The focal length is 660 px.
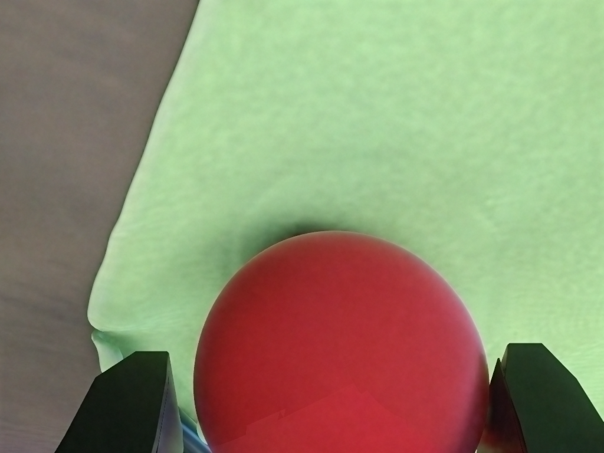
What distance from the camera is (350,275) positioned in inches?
4.07

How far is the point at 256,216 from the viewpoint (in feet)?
0.415

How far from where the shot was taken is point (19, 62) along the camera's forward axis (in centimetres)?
10.7

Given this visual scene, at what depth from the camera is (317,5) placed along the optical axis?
3.87 inches

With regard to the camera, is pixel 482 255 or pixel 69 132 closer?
pixel 69 132

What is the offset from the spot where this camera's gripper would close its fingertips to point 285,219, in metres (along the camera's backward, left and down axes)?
(-0.010, 0.008, -0.028)

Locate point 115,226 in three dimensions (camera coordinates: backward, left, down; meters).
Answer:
(-0.130, 0.037, 0.000)

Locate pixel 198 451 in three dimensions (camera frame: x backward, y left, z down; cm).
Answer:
(-17.6, 2.8, 6.0)

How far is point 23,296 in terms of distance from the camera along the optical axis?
146 mm

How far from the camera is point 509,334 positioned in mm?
155

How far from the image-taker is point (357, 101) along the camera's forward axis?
11.0 centimetres

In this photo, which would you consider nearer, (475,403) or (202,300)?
(475,403)

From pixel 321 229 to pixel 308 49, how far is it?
1.54 inches

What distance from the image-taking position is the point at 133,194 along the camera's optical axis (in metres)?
0.124

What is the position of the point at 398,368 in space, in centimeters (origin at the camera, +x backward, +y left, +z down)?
(-9.6, -1.4, 2.1)

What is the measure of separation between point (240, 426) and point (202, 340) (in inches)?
0.67

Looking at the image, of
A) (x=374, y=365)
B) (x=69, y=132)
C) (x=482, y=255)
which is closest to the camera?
(x=374, y=365)

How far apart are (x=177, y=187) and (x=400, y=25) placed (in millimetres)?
50

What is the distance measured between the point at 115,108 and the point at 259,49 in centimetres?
2.8

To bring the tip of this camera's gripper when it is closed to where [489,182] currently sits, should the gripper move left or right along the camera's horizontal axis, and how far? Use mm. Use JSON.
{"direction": "right", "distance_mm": 30}

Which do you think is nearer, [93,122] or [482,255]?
[93,122]

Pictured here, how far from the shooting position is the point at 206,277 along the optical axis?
13.8cm

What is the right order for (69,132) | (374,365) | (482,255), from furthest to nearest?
1. (482,255)
2. (69,132)
3. (374,365)

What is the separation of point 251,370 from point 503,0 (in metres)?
0.067

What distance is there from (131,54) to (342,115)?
0.118 ft

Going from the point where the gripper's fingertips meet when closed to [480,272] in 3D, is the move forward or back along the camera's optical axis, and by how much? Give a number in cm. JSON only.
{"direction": "forward", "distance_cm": 2.3}

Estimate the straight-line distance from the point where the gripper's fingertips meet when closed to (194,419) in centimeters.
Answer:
7.5
